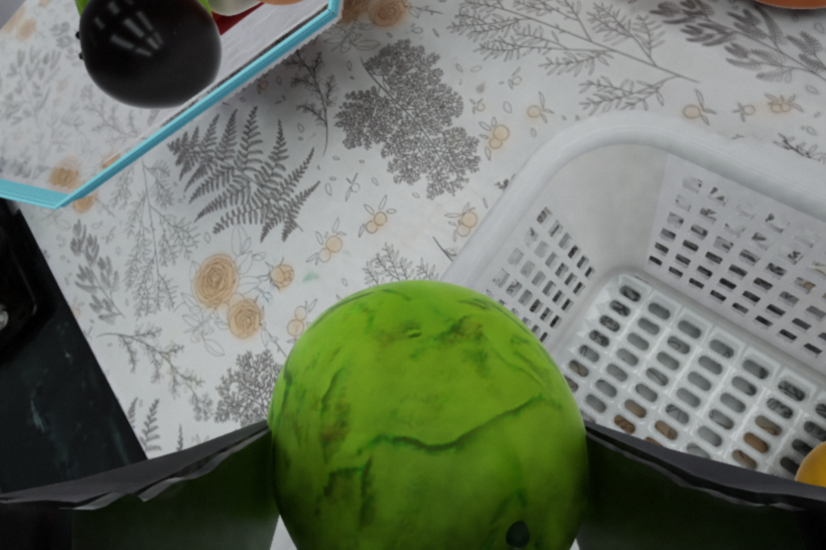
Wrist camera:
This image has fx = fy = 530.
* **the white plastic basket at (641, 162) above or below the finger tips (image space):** above
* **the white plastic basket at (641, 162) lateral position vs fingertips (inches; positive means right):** +3.5
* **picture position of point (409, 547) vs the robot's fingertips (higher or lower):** lower
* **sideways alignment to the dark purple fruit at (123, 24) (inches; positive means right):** -5.3
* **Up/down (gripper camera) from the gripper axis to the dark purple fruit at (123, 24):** up
